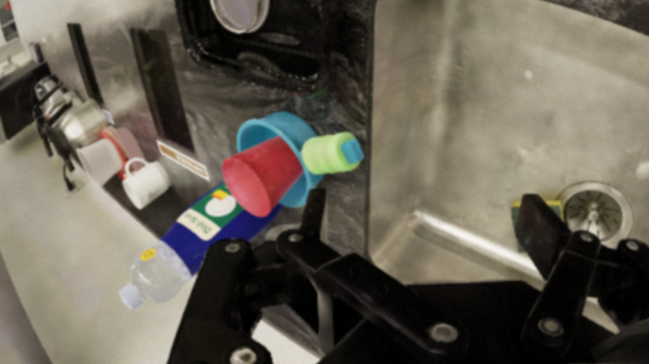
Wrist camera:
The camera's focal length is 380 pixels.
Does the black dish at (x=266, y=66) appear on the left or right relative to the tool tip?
My answer: left.

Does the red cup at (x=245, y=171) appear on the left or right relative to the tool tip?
My answer: left.

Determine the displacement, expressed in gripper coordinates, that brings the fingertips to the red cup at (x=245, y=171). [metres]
Shift 0.166m left, 0.087m down and 0.268m forward.

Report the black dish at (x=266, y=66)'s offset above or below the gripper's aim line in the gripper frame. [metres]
Move 0.041m up.

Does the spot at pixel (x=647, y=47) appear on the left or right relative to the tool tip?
My answer: right.

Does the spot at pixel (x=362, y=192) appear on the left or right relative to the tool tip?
My answer: left.

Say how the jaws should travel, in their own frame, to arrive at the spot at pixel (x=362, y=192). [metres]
It's 0.024m left, 0.109m down and 0.251m forward.

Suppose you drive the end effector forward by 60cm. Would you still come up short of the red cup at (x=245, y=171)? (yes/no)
no

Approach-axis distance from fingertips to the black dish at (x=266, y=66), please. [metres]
Estimated 0.241m.

